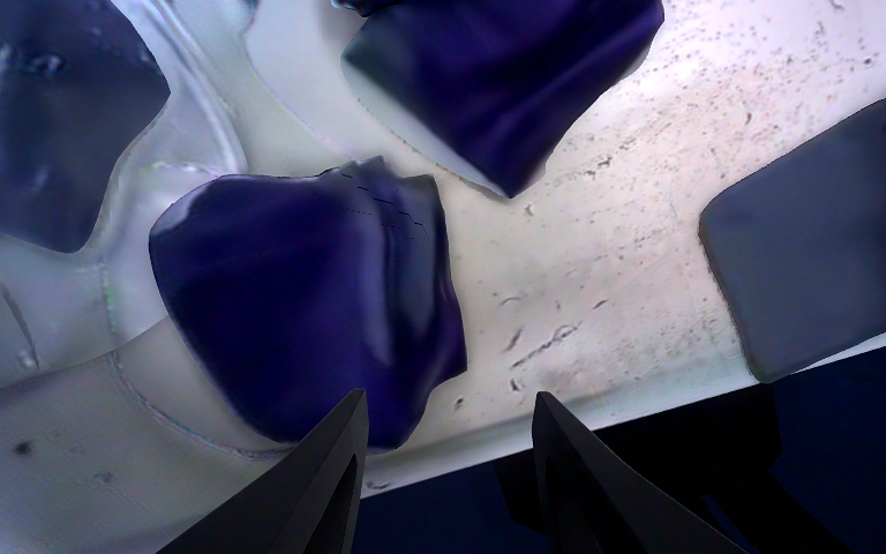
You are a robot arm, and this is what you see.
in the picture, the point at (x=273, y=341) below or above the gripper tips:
Above.
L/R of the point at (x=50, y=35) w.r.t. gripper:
Left.
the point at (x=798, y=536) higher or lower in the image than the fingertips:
Lower.
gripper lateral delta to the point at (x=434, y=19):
Left: 0.009 metres.
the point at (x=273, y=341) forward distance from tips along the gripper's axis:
0.154 metres.
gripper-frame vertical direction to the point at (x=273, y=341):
Down.
